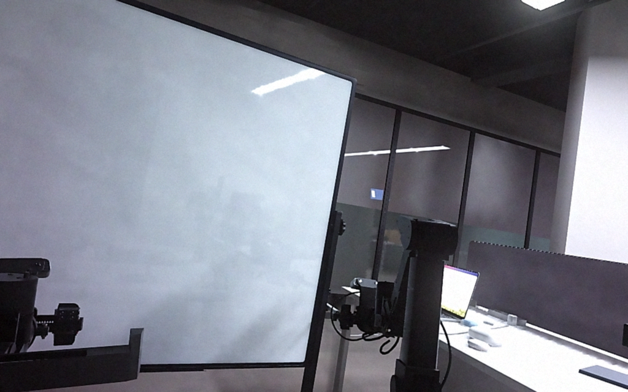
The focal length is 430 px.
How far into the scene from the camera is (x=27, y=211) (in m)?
0.960

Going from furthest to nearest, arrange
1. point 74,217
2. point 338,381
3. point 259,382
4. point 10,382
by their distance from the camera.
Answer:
point 259,382, point 338,381, point 74,217, point 10,382

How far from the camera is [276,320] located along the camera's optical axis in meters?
1.254

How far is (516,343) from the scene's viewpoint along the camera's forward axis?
1590 millimetres

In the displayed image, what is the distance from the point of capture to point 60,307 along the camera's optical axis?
624mm

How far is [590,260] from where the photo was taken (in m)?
1.739

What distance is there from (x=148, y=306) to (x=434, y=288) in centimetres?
73.0

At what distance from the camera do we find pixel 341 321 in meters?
1.060

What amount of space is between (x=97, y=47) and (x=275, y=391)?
229.0cm

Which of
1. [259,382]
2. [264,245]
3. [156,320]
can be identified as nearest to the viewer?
[156,320]

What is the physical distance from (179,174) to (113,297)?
0.343m

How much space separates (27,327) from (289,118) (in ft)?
2.866

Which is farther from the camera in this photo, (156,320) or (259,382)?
(259,382)

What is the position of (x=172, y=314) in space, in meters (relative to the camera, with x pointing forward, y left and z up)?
(1.117, 0.370, -0.310)

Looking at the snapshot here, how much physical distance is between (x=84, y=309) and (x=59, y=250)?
0.153 meters

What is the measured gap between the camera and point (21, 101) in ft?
3.101

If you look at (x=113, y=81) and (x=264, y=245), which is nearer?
(x=113, y=81)

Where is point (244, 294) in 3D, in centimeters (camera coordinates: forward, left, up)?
(120.4, 19.6, -27.7)

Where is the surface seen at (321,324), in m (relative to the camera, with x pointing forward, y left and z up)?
(1.304, -0.022, -0.394)

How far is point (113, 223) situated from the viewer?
1.041 meters

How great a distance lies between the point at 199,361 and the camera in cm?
115.5

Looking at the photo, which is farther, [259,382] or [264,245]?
[259,382]

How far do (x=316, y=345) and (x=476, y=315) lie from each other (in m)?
1.090
